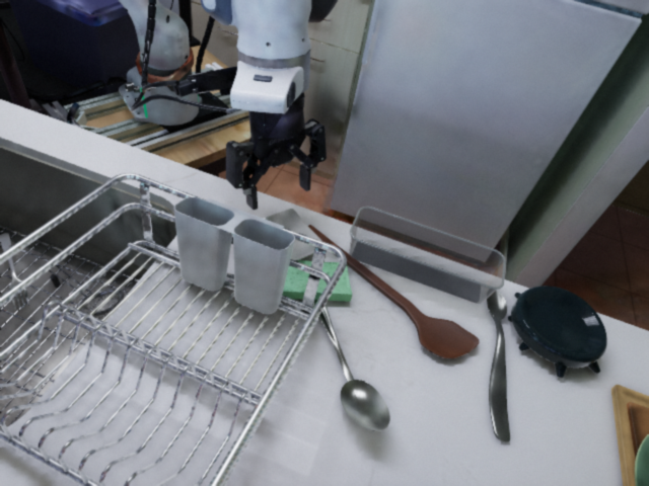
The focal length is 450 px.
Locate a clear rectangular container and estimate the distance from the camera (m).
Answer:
(456, 261), 0.712 m

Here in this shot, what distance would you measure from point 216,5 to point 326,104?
1488 mm

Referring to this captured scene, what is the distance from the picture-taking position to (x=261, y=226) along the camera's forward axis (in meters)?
0.566

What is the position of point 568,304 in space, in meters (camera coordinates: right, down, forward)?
(0.365, 0.092, 0.671)

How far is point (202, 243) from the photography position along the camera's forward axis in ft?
1.836

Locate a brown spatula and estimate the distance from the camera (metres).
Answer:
(451,340), 0.624 metres

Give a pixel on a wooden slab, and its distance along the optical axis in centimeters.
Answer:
[621,424], 57.3 centimeters

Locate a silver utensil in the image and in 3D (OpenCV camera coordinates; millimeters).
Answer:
[499, 305], at (267, 95, 684)

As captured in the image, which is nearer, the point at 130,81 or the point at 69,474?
the point at 69,474

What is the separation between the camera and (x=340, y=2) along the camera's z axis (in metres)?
1.653

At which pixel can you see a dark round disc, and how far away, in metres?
(555,318), 0.658 metres

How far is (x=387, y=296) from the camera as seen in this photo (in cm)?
66.1

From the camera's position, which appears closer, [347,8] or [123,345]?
[123,345]

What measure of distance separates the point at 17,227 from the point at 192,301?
58.4 cm

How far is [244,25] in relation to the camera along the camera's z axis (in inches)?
19.51

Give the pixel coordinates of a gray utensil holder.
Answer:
(201, 235)

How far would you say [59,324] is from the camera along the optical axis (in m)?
0.515

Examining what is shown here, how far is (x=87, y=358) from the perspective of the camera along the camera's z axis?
0.508 meters

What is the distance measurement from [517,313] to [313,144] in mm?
383

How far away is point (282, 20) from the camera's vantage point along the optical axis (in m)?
0.481

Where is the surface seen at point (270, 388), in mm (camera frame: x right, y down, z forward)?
(-49, 130, 401)

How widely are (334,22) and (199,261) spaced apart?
4.712 feet

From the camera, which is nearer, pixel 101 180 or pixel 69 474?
pixel 69 474
